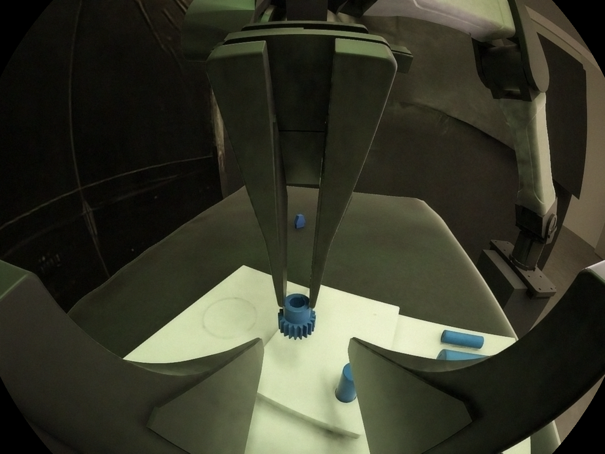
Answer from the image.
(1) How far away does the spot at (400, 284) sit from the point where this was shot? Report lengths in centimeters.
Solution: ~30.1 centimeters.
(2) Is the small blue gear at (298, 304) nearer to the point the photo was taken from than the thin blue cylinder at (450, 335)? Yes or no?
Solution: Yes.
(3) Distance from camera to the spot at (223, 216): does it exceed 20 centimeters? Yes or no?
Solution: Yes.
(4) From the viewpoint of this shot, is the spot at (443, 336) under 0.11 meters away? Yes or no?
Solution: No.
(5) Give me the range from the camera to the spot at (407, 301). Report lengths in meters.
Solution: ~0.268 meters.
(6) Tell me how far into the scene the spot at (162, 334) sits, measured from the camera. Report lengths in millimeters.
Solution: ~196 millimeters.
